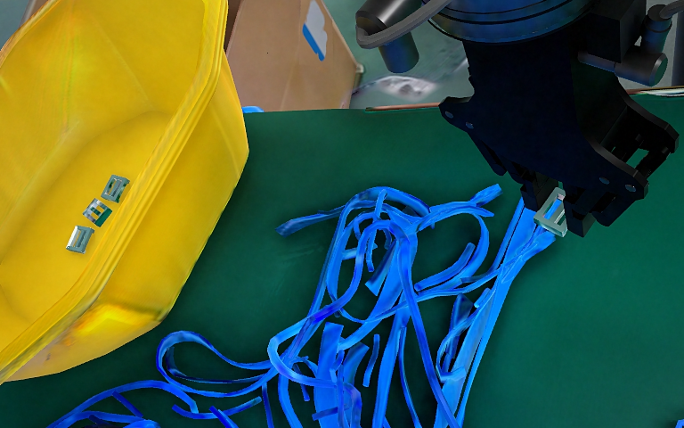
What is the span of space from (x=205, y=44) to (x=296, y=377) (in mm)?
197

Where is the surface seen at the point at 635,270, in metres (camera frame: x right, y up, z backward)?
(0.165, -0.032, -0.389)

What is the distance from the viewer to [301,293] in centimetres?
45.8

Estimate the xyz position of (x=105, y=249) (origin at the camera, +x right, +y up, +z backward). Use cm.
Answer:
(-12.6, -1.9, -36.8)

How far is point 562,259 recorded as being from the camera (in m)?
0.406

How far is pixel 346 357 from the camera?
1.363 ft

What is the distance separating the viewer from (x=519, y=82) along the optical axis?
0.238 m

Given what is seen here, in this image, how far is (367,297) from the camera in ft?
1.443

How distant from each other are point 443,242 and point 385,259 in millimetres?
48

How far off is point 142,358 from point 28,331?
0.119 metres

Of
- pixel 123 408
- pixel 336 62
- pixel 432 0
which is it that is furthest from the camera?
pixel 336 62

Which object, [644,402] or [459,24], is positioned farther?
[644,402]

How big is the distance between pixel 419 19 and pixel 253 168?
371 mm

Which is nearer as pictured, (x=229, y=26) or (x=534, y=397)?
(x=534, y=397)

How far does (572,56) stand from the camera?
21.0 cm

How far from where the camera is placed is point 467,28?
19.2 cm

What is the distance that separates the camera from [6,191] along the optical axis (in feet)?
1.702

